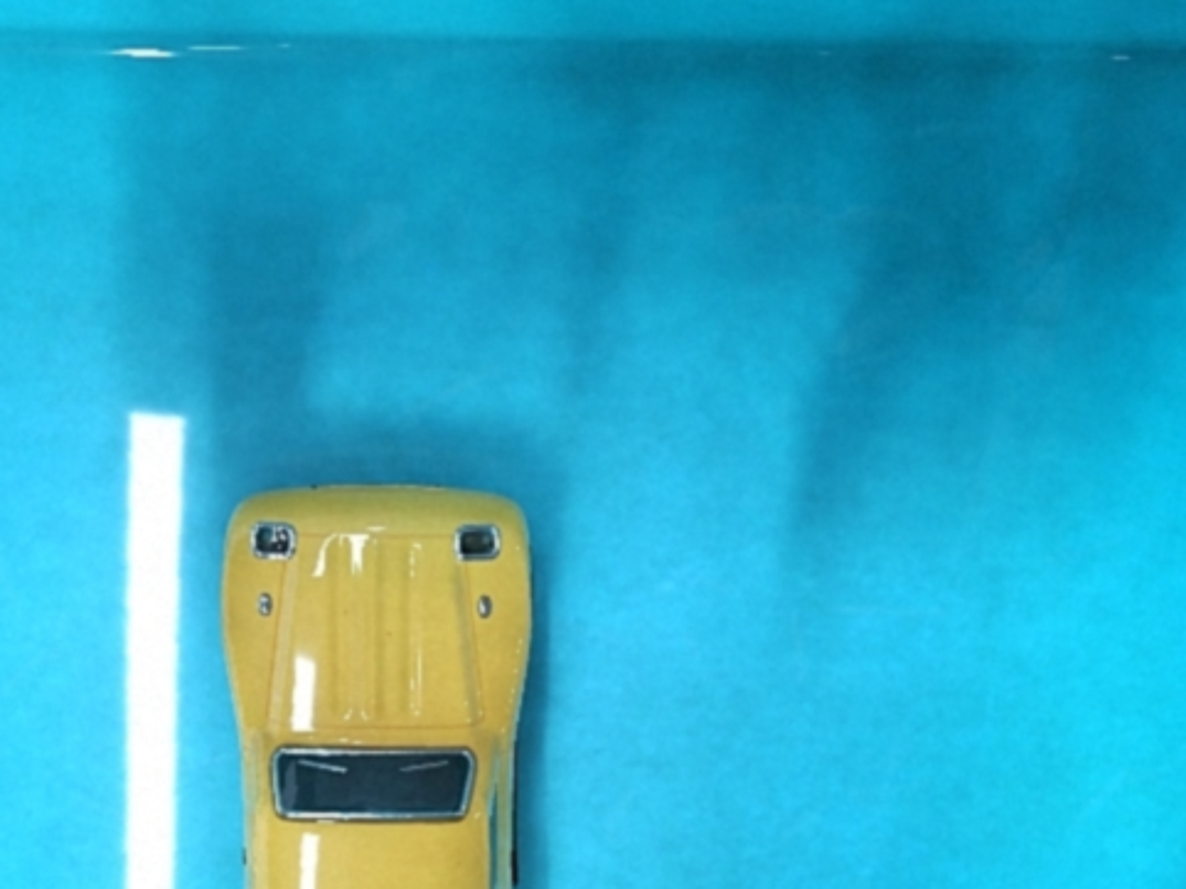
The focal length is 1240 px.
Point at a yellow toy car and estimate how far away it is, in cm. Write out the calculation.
Pixel: (355, 631)
Edge pixels: (241, 795), (516, 795)
Size in pixels = 516 - 241 = 275 px
Actual size ~ 4.2 cm
Distance = focal length * actual size / size in pixels = 1240 * 4.2 / 275 = 18.9 cm
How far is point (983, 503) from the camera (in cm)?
20.2
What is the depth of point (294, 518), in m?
0.18
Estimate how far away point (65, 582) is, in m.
0.21
